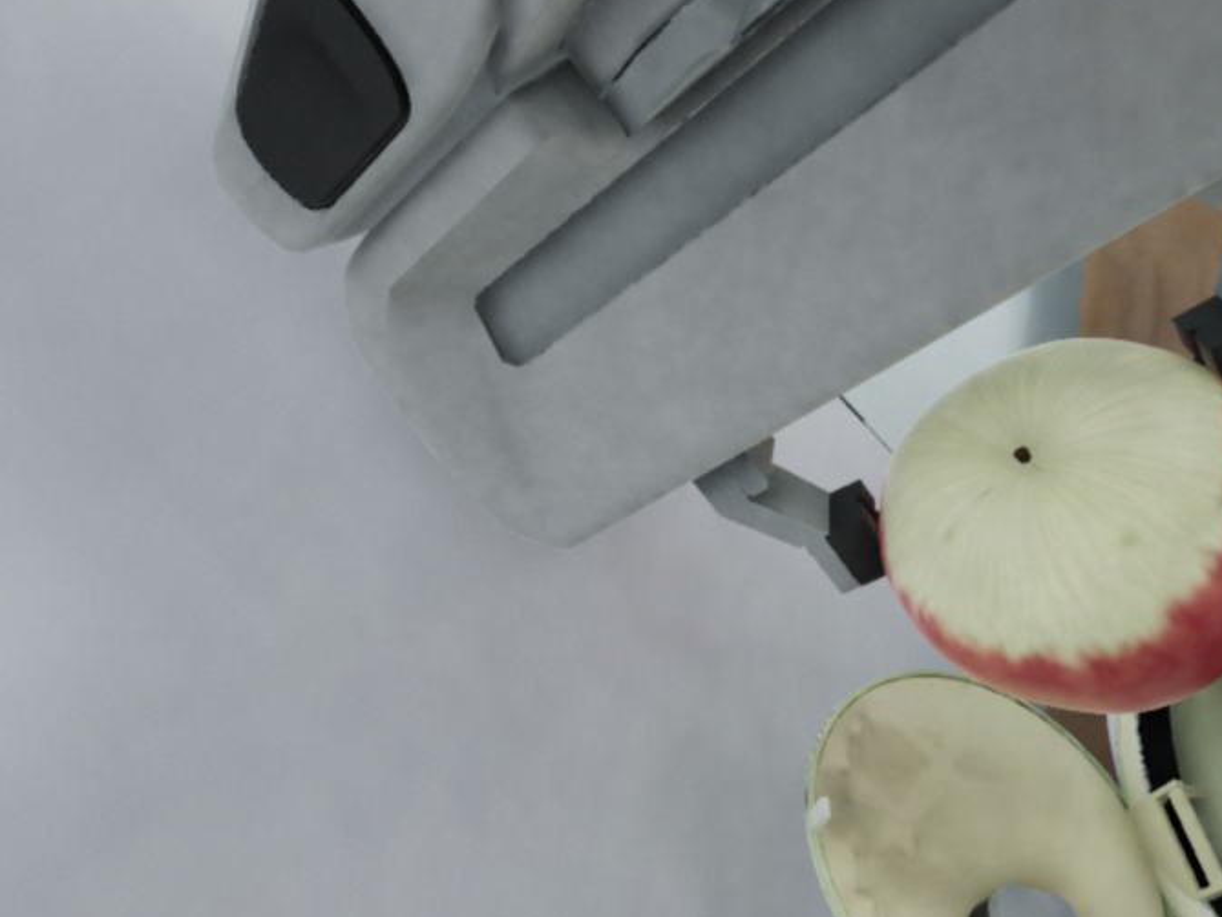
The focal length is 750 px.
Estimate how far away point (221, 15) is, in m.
0.192
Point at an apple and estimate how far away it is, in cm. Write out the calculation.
Position in the image: (1074, 452)
Edge pixels: (1041, 703), (1131, 341)
Apparent span = sqrt((1131 - 1041)^2 + (703 - 341)^2) = 373 px
Real span ≈ 6.8 cm
Distance = focal length * real span / apparent span = 750 * 6.8 / 373 = 13.7 cm
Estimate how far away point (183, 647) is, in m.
0.164
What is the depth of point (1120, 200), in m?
0.114
